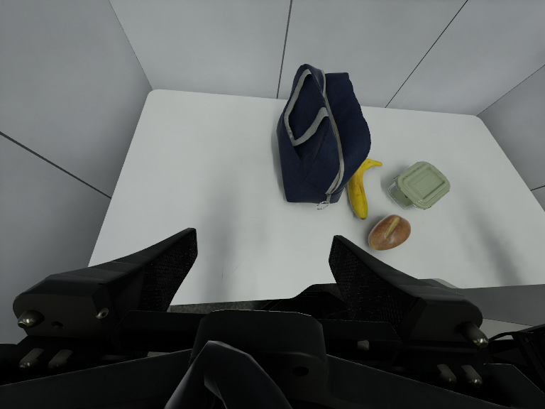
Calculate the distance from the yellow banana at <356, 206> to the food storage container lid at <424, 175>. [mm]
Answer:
206
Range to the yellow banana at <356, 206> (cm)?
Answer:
43.6
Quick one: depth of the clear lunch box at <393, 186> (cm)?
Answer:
46.8
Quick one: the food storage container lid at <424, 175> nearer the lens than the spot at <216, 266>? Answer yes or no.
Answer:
no
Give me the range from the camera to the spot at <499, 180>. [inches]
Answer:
22.4
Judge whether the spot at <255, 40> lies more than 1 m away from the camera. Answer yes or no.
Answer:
no
